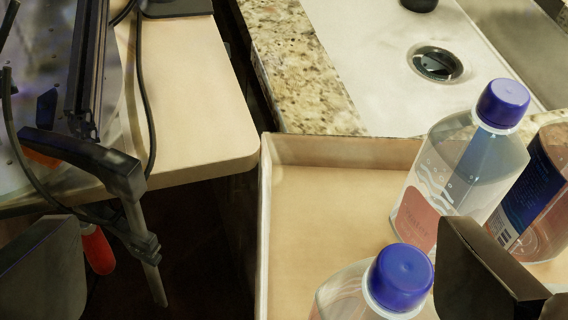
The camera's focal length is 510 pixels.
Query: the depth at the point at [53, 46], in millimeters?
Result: 490 mm
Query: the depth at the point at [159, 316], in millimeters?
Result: 1260 mm
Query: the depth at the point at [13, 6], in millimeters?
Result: 301 mm
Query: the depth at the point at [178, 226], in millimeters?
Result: 1425 mm
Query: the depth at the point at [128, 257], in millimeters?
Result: 1352 mm
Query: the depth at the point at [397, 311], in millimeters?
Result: 247 mm
